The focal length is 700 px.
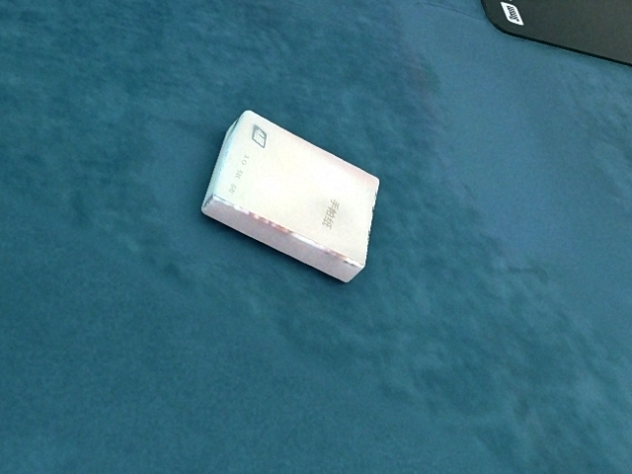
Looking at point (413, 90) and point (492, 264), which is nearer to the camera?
point (492, 264)

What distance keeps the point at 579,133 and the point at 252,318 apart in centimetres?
30.0

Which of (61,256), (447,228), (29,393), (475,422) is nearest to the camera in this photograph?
(29,393)

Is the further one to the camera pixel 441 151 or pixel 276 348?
pixel 441 151

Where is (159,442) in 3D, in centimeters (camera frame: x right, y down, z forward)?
(-5.7, 7.5, 25.3)

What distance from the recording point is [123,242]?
11.36 inches

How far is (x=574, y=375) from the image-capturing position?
0.363 m

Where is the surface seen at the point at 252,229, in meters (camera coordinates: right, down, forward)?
(-0.028, -0.003, 0.311)

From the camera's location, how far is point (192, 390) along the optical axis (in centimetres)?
26.9

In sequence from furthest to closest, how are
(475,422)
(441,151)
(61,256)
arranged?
(441,151) → (475,422) → (61,256)

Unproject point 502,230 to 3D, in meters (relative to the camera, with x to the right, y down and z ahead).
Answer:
(0.105, -0.004, 0.397)

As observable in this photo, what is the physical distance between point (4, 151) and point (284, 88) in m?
0.153

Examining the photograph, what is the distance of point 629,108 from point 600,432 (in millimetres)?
284

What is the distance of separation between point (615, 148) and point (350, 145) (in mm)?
225

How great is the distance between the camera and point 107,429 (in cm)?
24.8

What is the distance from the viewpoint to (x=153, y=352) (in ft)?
0.886

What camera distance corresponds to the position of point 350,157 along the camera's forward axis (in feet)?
1.226

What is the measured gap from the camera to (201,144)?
0.334 m

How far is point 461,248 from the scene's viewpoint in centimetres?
37.5

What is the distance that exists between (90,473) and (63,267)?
3.15 inches

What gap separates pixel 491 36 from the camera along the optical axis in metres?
0.501

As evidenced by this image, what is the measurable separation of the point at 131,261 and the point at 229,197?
0.161ft

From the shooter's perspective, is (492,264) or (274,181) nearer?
(274,181)
